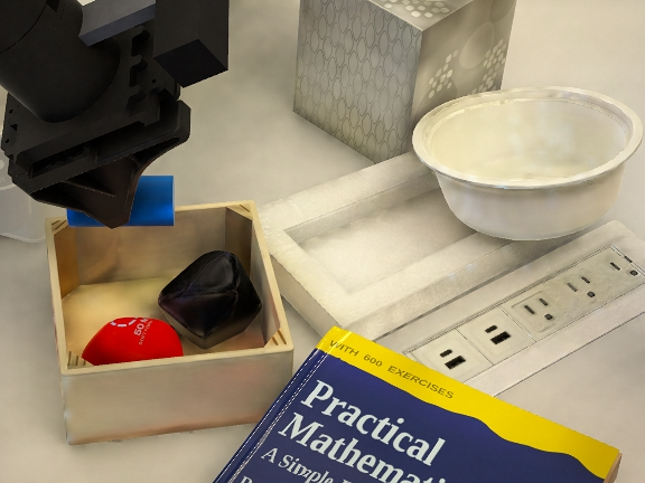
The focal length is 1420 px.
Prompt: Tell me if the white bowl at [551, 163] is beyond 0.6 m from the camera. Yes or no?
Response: yes

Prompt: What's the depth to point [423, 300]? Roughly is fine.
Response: Looks like 0.91 m.

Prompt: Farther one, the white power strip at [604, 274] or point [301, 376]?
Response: The white power strip at [604, 274] is the farther one.

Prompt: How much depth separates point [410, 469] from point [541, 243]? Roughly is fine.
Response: It's 0.19 m deeper.

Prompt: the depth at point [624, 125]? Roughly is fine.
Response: Its depth is about 0.95 m.

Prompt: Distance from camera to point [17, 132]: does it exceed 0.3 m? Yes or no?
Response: yes

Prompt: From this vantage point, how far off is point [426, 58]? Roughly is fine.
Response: About 0.96 m from the camera.

